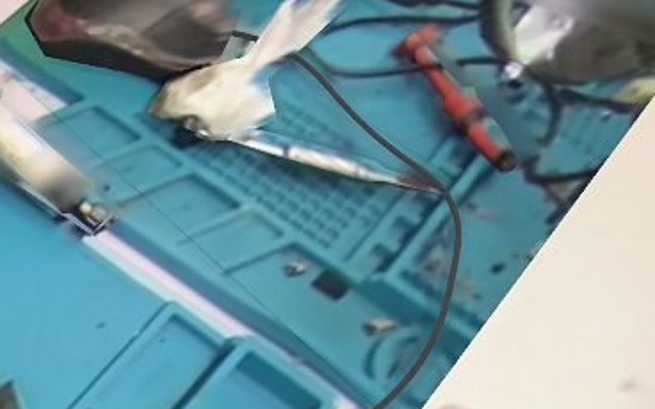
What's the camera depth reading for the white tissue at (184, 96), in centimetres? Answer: 68.7 centimetres
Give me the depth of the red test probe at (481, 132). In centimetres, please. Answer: 70.0 centimetres
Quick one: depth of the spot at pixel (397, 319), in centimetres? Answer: 64.8 centimetres
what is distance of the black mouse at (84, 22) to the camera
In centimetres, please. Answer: 68.2 centimetres
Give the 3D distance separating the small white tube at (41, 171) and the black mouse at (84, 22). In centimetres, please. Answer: 8.3 centimetres
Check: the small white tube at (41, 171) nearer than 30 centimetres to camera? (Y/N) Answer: N
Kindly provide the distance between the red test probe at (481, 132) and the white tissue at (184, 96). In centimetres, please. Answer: 14.8 centimetres
